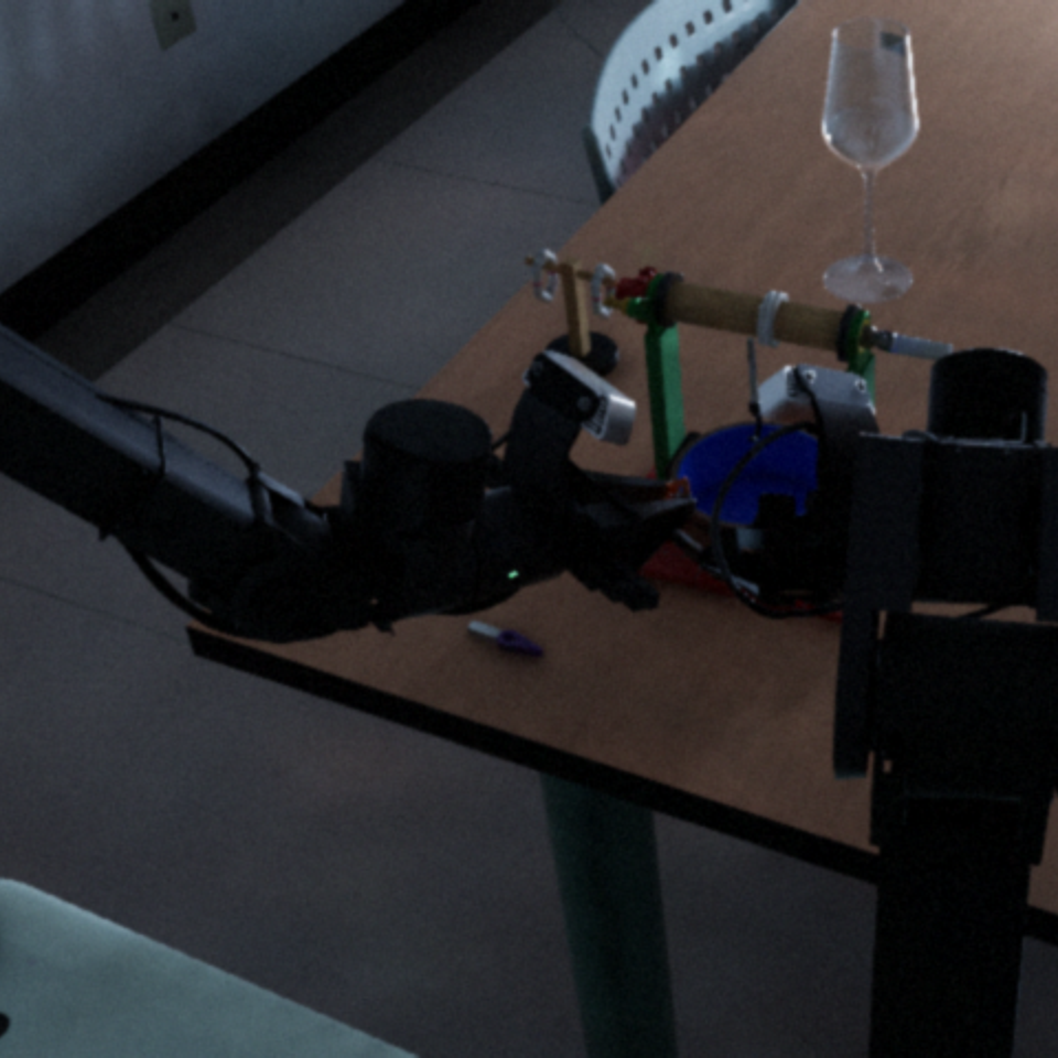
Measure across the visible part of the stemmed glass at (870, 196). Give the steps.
True size ≈ 23.2 cm
Endpoints: (870, 17), (870, 303)
Apparent size = 303 - 17 = 286 px
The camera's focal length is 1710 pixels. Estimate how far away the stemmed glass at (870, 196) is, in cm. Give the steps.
Depth = focal length * true size / apparent size = 1710 * 23.2 / 286 = 138.7 cm
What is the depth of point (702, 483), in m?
1.234
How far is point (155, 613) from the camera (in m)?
2.310
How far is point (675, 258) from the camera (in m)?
1.507
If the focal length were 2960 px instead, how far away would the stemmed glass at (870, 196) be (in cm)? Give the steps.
Depth = focal length * true size / apparent size = 2960 * 23.2 / 286 = 240.1 cm
